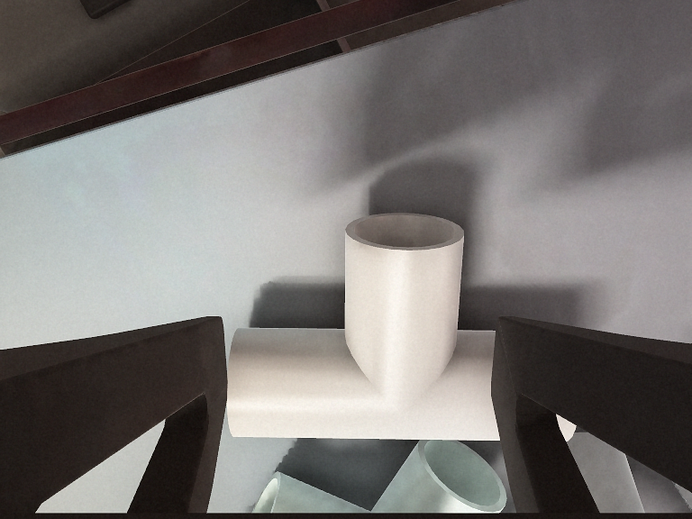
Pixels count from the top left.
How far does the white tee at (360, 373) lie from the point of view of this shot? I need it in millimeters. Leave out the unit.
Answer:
133
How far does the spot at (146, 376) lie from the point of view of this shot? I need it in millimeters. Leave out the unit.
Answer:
67
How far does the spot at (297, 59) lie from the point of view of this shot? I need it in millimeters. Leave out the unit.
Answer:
479
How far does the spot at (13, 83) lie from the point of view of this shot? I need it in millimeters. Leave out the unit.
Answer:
550
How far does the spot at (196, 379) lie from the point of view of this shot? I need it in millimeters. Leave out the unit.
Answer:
85
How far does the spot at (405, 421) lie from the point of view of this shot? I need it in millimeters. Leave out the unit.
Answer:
134
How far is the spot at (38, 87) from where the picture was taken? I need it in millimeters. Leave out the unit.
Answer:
557
